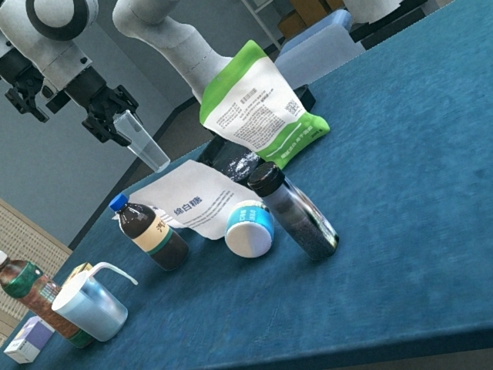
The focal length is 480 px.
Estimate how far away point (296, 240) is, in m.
0.554
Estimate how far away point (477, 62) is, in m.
0.656
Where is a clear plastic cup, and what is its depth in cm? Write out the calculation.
Position in the image: (129, 127)
Edge pixels: (121, 121), (163, 169)
Size in the image = sqrt((163 - 121)**2 + (169 - 121)**2) = 64 px
True size ~ 13.5 cm
Depth = focal length * true size / size in the image = 480 * 13.5 / 64 = 101.2 cm
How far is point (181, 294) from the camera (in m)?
0.729
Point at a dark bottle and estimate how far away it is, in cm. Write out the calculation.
Position in the image: (138, 215)
Edge pixels: (123, 206), (181, 263)
Size in the image = sqrt((181 - 123)**2 + (263 - 206)**2) = 81 px
True size ~ 13.6 cm
Depth = focal length * true size / size in the image = 480 * 13.6 / 81 = 80.6 cm
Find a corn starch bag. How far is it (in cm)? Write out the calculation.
Position in the image: (266, 102)
Edge pixels: (219, 73), (293, 156)
Size in the image = sqrt((293 - 219)**2 + (156 - 73)**2) = 111 px
True size ~ 18.8 cm
Depth = focal length * true size / size in the image = 480 * 18.8 / 111 = 81.3 cm
